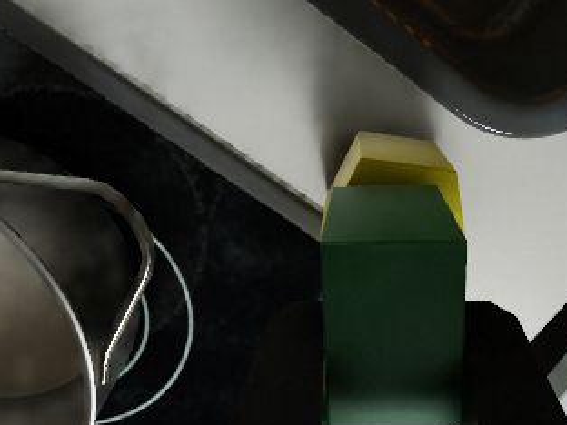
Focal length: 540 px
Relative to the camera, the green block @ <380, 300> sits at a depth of 94 mm.
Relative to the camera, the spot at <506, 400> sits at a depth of 87 mm.
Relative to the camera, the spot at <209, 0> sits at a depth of 166 mm.
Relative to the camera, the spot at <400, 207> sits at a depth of 109 mm.
